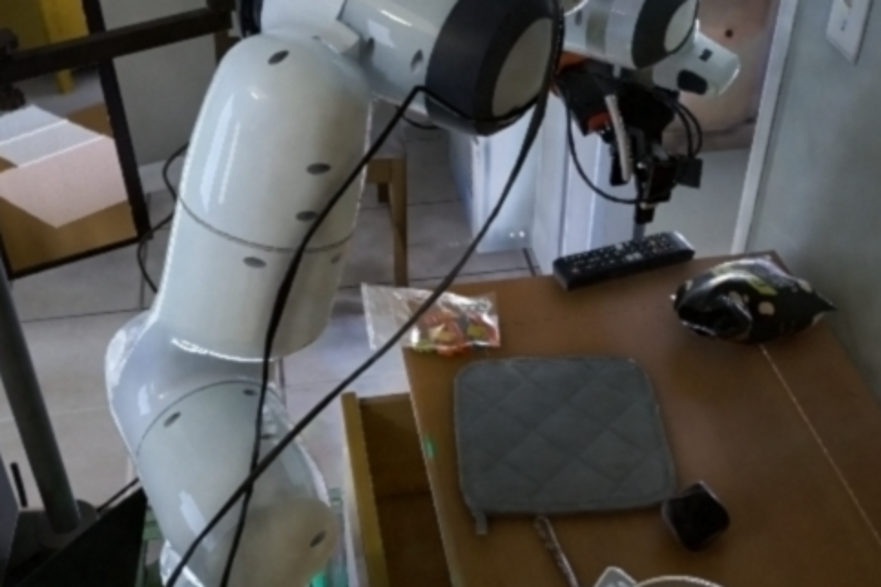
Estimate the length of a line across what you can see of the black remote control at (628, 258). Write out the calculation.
True span ≈ 17.2 cm
Endpoints: (555, 277), (687, 244)
Span in pixels = √((687 − 555)² + (277 − 244)²) = 136 px
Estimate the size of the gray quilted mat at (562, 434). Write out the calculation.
True span ≈ 21.2 cm
Endpoints: (458, 450), (660, 420)
Span in pixels = √((660 − 458)² + (450 − 420)²) = 204 px
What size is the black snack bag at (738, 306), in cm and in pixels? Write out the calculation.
True span ≈ 14.3 cm
Endpoints: (687, 325), (806, 282)
Span in pixels = √((806 − 687)² + (325 − 282)²) = 127 px
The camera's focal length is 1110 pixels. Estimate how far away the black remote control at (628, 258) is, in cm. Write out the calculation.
Distance = focal length × true span ÷ span in pixels = 1110 × 17.2 ÷ 136 = 140.4 cm
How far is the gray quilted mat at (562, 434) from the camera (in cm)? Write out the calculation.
Distance = focal length × true span ÷ span in pixels = 1110 × 21.2 ÷ 204 = 115.4 cm
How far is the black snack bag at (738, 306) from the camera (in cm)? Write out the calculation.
Distance = focal length × true span ÷ span in pixels = 1110 × 14.3 ÷ 127 = 125.0 cm
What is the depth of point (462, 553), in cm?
101.4
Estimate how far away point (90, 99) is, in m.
2.611
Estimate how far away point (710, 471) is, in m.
1.099
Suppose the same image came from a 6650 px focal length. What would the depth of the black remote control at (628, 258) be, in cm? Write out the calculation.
Distance = focal length × true span ÷ span in pixels = 6650 × 17.2 ÷ 136 = 841.0 cm
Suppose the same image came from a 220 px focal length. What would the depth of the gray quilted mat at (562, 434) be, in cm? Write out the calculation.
Distance = focal length × true span ÷ span in pixels = 220 × 21.2 ÷ 204 = 22.9 cm
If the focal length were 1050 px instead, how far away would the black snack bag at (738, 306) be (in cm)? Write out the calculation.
Distance = focal length × true span ÷ span in pixels = 1050 × 14.3 ÷ 127 = 118.2 cm
